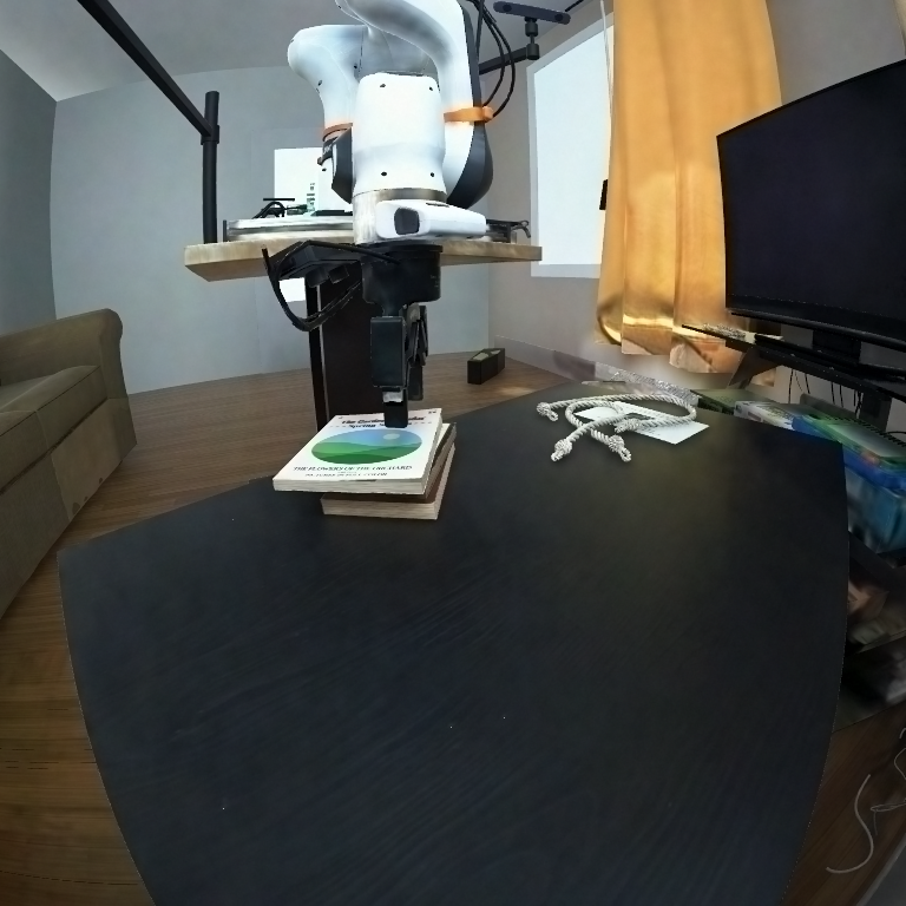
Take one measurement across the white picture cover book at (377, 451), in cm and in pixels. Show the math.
True span ≈ 13.6 cm
Edges: (299, 451), (435, 451)
Apparent span = 435 − 299 = 136 px
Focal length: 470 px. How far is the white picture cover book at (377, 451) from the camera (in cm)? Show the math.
Depth = focal length × true span ÷ apparent span = 470 × 13.6 ÷ 136 = 47.0 cm
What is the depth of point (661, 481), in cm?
47.1
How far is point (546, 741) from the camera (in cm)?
19.5
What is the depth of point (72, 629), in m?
0.242
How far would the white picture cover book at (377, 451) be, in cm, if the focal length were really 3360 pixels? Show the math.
Depth = focal length × true span ÷ apparent span = 3360 × 13.6 ÷ 136 = 336.0 cm
